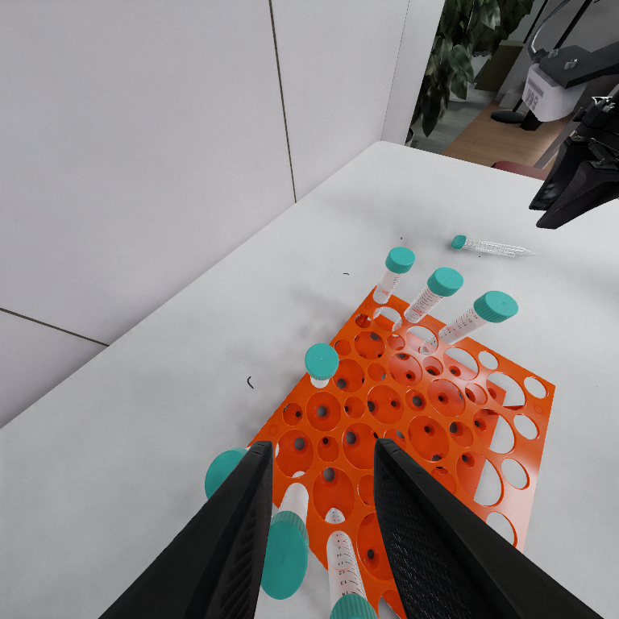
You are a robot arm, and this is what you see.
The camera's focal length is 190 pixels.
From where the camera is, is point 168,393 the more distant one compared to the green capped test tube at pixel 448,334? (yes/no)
yes
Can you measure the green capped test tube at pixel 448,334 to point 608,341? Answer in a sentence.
In the real scene, the green capped test tube at pixel 448,334 and point 608,341 are separated by 252 mm, point to point.
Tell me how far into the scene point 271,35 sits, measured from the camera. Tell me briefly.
Point 271,35 has a depth from the camera of 227 mm.
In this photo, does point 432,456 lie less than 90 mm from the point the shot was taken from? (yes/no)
no
